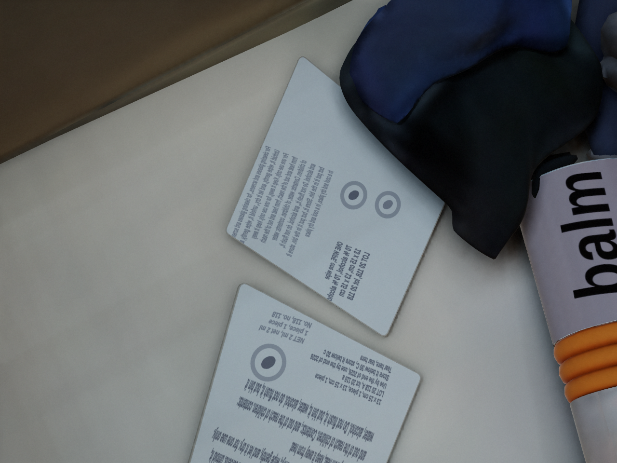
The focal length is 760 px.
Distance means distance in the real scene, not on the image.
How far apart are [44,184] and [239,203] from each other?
55 mm

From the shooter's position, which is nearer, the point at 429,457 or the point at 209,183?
the point at 429,457

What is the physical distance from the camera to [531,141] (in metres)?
0.18

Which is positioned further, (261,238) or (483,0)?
(261,238)

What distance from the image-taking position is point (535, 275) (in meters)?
0.18

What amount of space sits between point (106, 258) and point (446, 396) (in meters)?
0.10

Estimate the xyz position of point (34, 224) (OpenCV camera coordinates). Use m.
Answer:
(-0.075, -0.002, 0.208)

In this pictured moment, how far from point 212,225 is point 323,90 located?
48 millimetres

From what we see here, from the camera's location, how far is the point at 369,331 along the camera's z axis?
0.20 m

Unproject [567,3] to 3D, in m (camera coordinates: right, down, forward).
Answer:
(0.064, -0.056, 0.187)

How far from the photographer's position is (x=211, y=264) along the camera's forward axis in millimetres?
202

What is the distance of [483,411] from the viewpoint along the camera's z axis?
189mm

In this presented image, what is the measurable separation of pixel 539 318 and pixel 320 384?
0.06 metres

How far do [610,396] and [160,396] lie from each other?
0.11 metres

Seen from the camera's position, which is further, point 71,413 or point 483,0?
point 71,413

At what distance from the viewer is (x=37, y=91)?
0.20 metres

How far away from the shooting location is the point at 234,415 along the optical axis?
0.624 ft

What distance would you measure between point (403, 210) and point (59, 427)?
0.10 meters

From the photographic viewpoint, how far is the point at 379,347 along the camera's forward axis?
0.19 meters

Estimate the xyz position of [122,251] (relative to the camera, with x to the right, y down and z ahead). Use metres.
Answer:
(-0.050, 0.006, 0.205)

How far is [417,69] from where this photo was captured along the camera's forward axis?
0.18 metres
